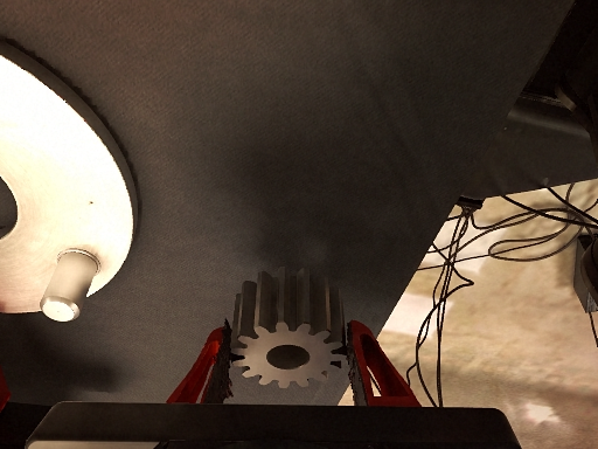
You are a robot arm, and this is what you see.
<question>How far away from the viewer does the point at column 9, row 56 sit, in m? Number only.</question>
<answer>0.169</answer>
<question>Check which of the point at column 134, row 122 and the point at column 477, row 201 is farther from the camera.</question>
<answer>point at column 477, row 201</answer>
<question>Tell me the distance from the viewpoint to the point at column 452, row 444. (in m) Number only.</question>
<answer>0.117</answer>
